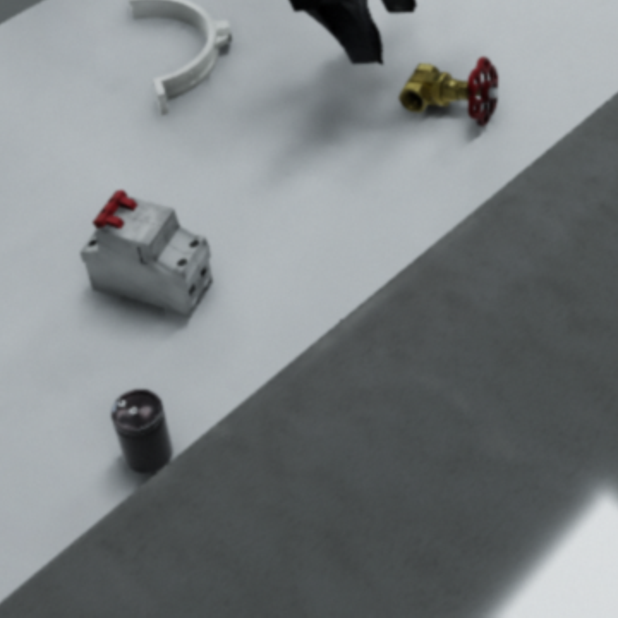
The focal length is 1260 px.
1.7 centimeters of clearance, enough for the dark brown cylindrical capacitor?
no
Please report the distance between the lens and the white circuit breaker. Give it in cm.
The white circuit breaker sits about 80.2 centimeters away.
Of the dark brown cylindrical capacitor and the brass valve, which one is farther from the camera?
That would be the brass valve.
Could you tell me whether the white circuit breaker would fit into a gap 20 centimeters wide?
yes
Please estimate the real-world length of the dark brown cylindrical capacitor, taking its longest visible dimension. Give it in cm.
5.3 centimeters.
